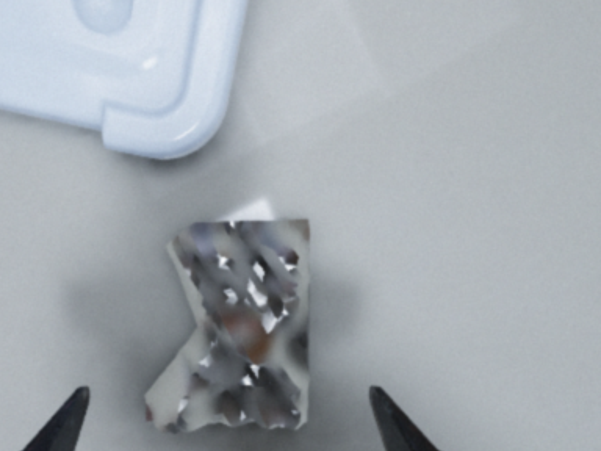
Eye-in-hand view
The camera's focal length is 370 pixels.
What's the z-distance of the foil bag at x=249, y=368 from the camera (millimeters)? about 185 mm
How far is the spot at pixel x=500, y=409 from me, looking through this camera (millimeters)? about 225 mm
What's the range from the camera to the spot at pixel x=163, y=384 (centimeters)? about 16.9 cm
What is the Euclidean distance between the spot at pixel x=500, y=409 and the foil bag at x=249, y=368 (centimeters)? about 14.1 cm
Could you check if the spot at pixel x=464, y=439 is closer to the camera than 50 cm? yes
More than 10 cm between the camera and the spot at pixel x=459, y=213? yes
